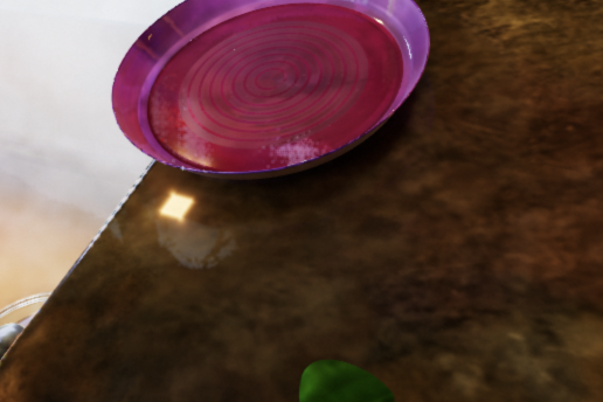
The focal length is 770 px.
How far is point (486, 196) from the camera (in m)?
0.363
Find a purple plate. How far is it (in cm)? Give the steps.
Pixel: (274, 74)
Opposite edges: (113, 113), (430, 33)
Size in the image = sqrt((430 - 113)^2 + (113 - 33)^2) = 327 px
True size: about 18.8 cm
Depth = focal length * true size / size in the image = 770 * 18.8 / 327 = 44.3 cm
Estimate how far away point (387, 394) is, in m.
0.153
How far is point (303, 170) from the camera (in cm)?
39.3
